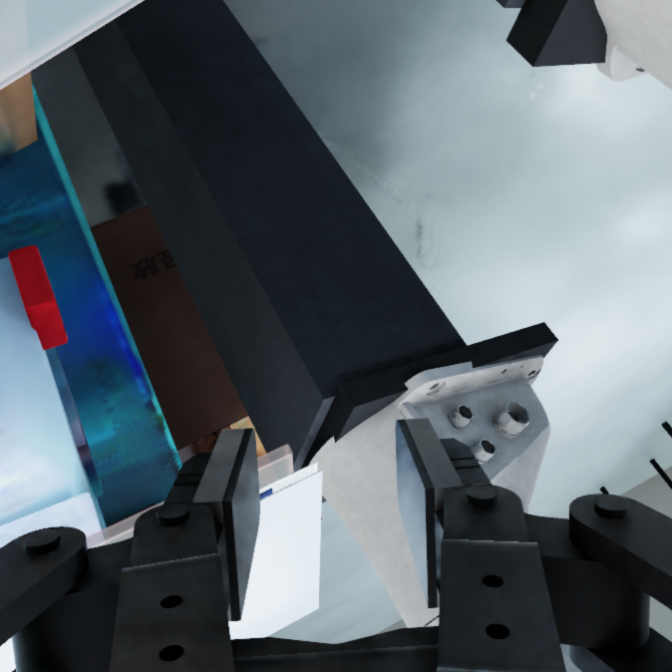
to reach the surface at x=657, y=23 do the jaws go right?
yes
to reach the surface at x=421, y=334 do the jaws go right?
yes
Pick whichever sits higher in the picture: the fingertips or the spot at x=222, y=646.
In the picture, the fingertips appear higher than the spot at x=222, y=646.
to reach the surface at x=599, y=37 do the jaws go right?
yes
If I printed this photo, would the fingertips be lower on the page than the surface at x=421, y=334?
Yes.
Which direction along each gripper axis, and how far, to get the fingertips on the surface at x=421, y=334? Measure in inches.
It's 3.3 in right, 2.7 in down and 16.4 in forward.
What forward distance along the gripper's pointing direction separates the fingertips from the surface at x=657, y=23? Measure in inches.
5.3 in.
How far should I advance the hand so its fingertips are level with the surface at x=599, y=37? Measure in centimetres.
17.4 cm from the fingertips.
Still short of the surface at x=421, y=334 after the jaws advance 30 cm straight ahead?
yes
